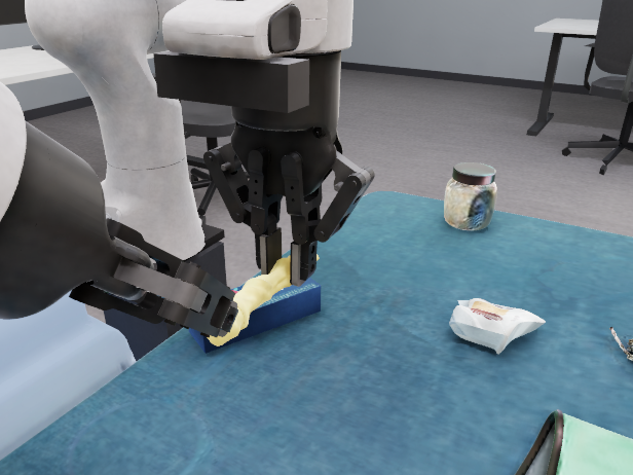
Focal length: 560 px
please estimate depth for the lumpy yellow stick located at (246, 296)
39.5 centimeters
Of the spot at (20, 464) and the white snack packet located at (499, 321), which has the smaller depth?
The spot at (20, 464)
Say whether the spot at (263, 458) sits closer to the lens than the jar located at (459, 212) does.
Yes
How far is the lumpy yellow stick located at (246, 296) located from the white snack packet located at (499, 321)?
34.8 centimeters
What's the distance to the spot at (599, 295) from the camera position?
75.2 centimeters
